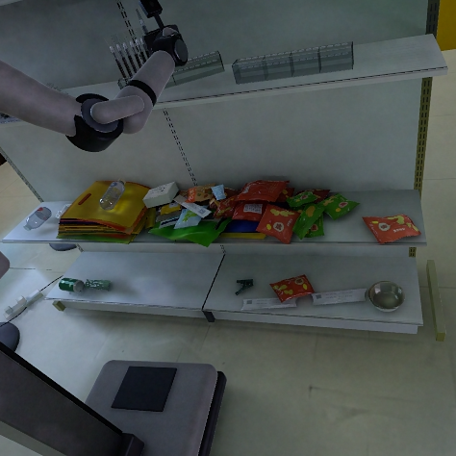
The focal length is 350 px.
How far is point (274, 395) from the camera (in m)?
1.32
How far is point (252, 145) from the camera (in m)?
1.30
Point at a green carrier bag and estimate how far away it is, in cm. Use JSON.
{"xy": [198, 231], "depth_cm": 131.5}
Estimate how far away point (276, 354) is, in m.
1.44
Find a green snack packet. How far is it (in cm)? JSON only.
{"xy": [315, 213], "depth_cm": 123.5}
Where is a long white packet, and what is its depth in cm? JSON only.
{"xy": [346, 295], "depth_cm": 142.4}
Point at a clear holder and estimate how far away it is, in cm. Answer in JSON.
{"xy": [309, 59], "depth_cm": 85.1}
